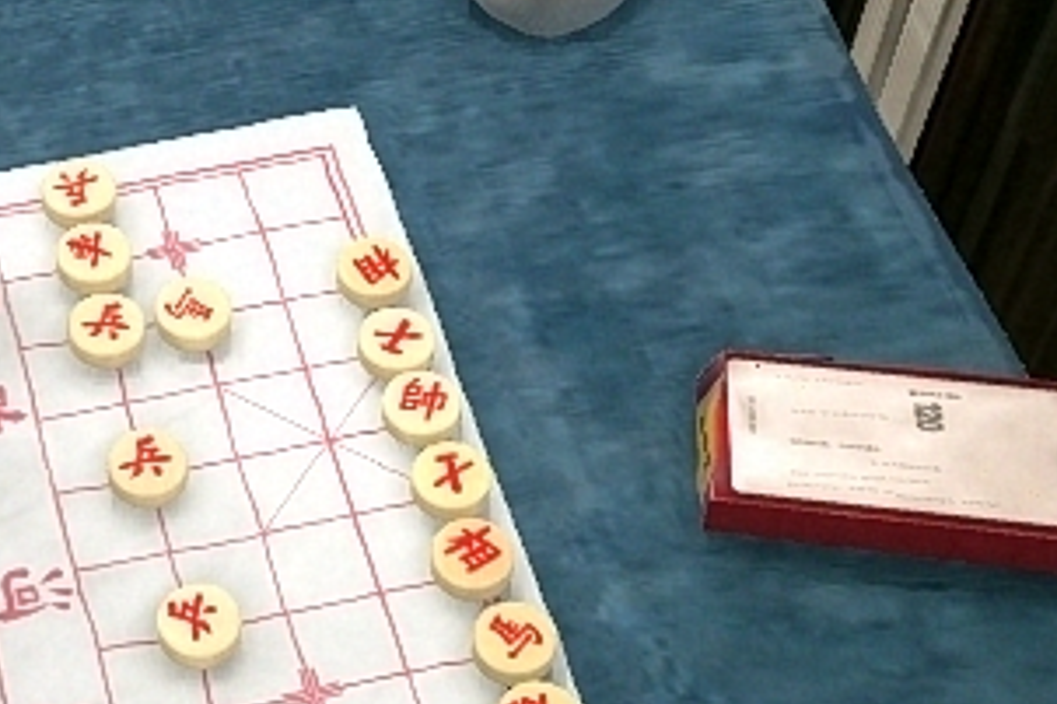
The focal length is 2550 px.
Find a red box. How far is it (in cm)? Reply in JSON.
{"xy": [992, 457], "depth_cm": 79.7}
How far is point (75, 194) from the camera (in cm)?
85.8
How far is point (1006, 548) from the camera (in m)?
0.787
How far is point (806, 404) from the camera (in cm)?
80.6
